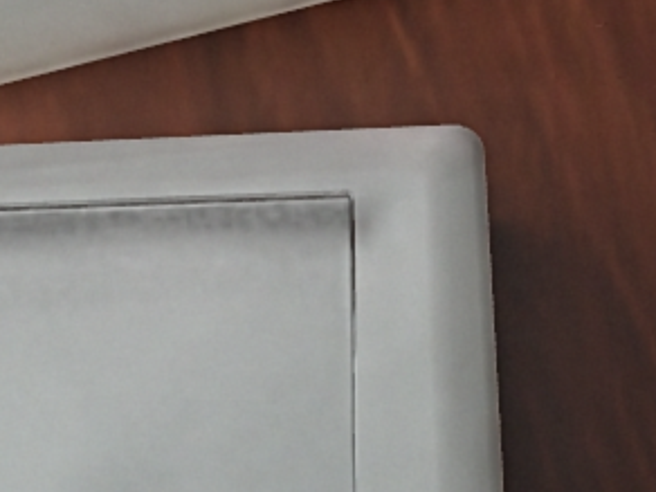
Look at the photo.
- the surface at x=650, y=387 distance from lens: 7 inches
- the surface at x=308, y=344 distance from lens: 5 inches
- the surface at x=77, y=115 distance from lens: 8 inches
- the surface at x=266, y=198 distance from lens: 6 inches
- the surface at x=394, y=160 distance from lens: 5 inches
